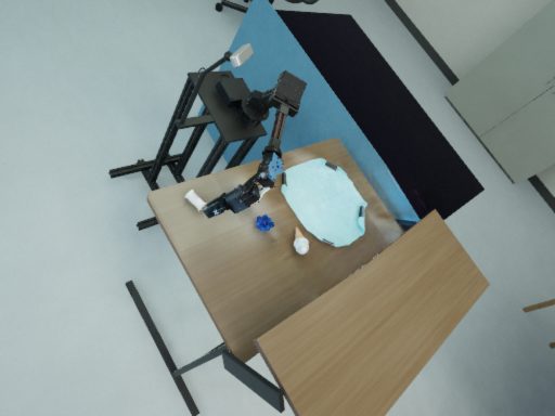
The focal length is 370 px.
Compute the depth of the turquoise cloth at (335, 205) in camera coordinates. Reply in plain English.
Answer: The distance between the lens and the turquoise cloth at (335, 205) is 123.4 centimeters.
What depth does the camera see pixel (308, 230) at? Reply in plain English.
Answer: The depth of pixel (308, 230) is 112.0 centimeters.
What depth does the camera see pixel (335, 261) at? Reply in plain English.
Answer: Along the camera's viewing axis, pixel (335, 261) is 111.9 centimeters out.
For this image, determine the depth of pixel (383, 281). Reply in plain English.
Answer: Measured from the camera, pixel (383, 281) is 99.4 centimeters away.
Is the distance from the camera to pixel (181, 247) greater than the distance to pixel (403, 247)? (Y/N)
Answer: N
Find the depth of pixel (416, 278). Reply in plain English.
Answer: The distance from the camera to pixel (416, 278) comes out to 106.4 centimeters.
